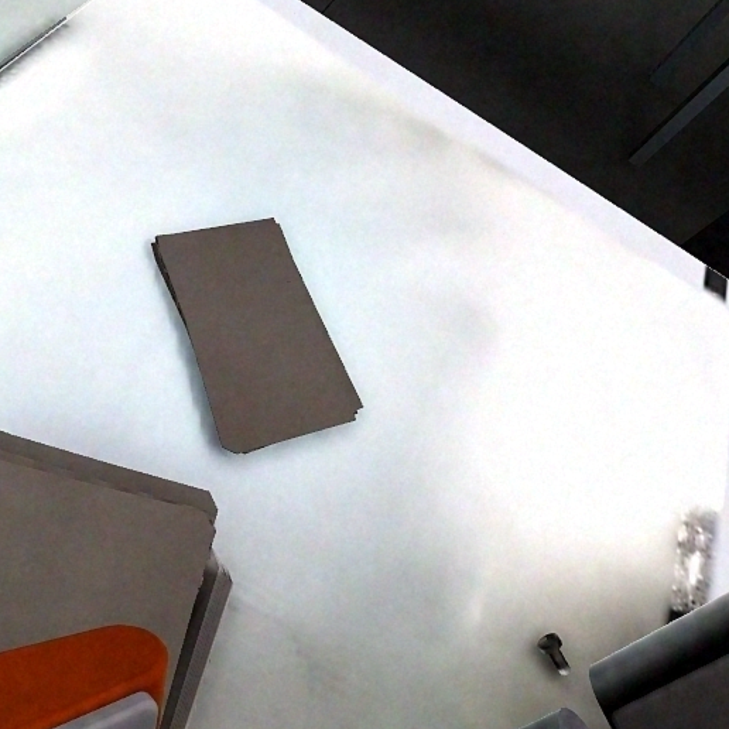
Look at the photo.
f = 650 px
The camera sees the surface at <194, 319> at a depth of 28.3 centimetres.
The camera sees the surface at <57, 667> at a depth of 9.6 centimetres.
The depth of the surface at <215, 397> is 27.2 centimetres.
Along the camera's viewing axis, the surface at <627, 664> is 10.6 centimetres out.
